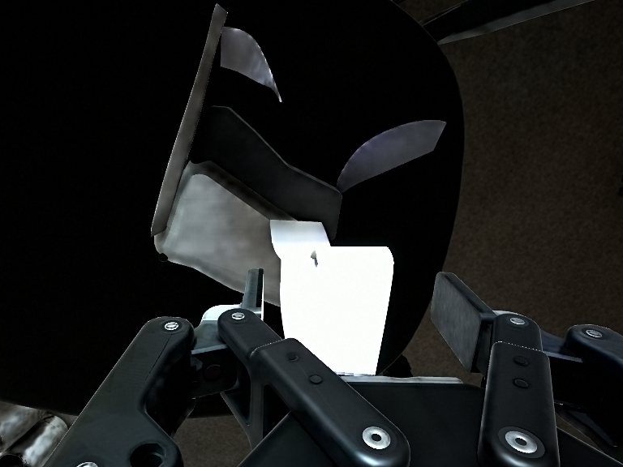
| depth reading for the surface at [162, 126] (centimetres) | 32 |
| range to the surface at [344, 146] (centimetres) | 34 |
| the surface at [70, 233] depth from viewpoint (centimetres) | 34 |
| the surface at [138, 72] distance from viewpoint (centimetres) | 30 |
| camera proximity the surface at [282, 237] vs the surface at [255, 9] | surface at [282, 237] |
